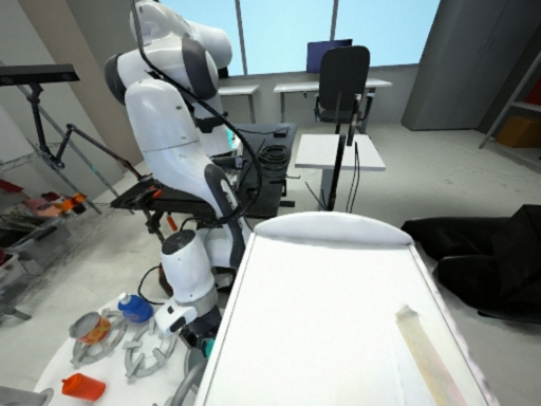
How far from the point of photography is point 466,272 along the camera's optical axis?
91.9 cm

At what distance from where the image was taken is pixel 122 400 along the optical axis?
1.457 feet

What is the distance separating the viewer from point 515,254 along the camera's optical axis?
838 millimetres

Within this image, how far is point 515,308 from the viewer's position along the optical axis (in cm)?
80.9

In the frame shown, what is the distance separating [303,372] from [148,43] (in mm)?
577

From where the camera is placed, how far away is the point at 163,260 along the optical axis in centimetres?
36.3

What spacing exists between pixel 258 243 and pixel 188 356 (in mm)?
442

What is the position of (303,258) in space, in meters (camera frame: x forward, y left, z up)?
(0.280, -0.050, -0.083)

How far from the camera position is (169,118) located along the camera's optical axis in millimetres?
317

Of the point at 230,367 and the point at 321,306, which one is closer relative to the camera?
the point at 230,367

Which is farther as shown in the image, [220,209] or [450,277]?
[450,277]

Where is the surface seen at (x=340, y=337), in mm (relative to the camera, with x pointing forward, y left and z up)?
(199, -75, -144)

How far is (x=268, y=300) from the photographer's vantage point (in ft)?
0.770

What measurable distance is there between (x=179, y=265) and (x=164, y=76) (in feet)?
1.142

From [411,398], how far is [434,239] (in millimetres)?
1271

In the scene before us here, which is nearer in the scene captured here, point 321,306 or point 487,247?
point 321,306

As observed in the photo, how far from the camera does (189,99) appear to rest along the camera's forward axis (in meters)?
0.393
